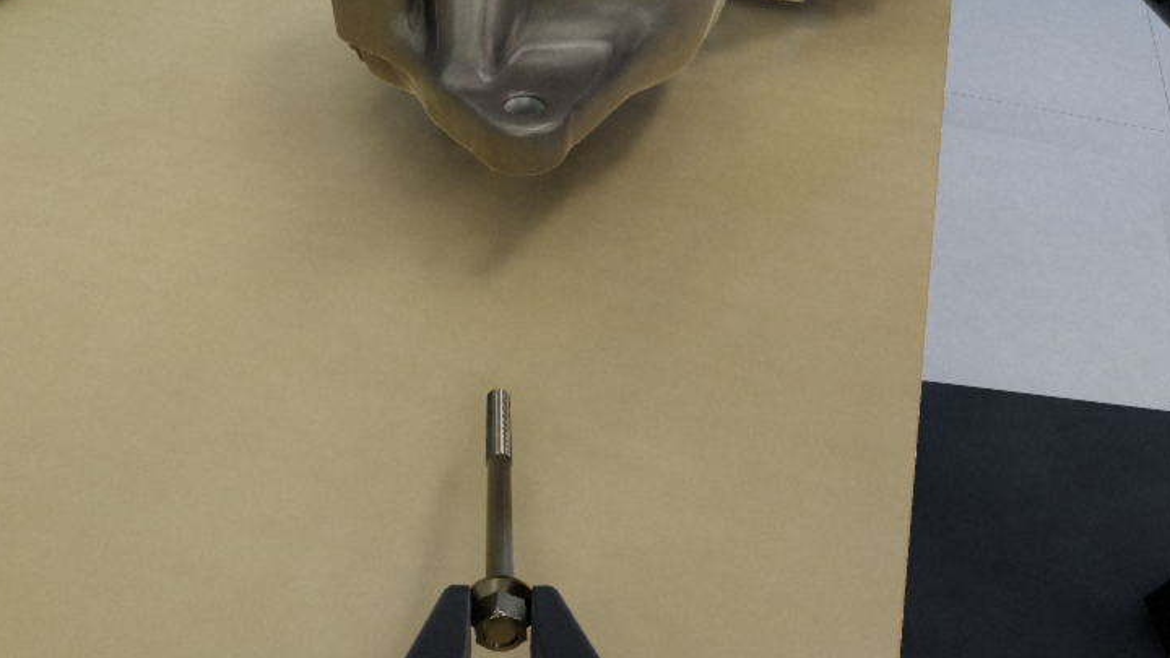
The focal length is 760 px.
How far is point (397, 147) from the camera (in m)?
0.274
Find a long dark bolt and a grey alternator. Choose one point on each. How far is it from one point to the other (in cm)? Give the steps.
Long dark bolt: at (491, 597), depth ~ 10.3 cm
Grey alternator: at (554, 34), depth ~ 19.8 cm
Gap in the image plane ~ 11.6 cm
Depth gap = 19.8 - 10.3 = 9.5 cm
Straight-line distance = sqrt(gap in the image plane**2 + depth gap**2) = sqrt(11.6**2 + 9.5**2) = 15.0 cm
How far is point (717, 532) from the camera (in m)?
0.166
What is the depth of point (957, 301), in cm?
126.0
